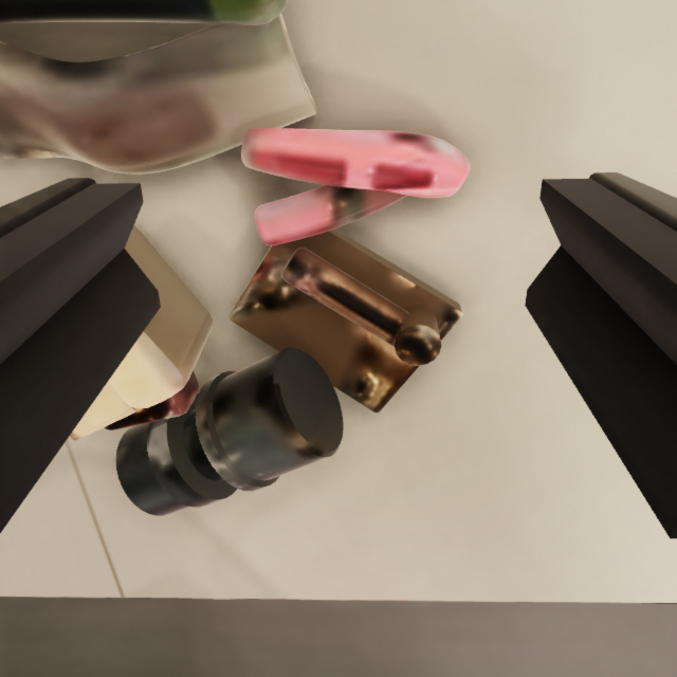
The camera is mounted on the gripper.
Between the grey plastic pipe coupling near x=168, y=457 and the pink plastic clip near x=405, y=161, the one more in the foreground is the pink plastic clip.
The distance between the lens and the brown metal plate near x=309, y=300 is 6.4 inches.
The spot at pixel x=167, y=48 has a depth from the camera of 4.7 inches.
In this image, the depth of the spot at pixel x=398, y=385 is roughly 6.9 inches.
Looking through the camera, the spot at pixel x=32, y=347 is about 2.8 inches away.
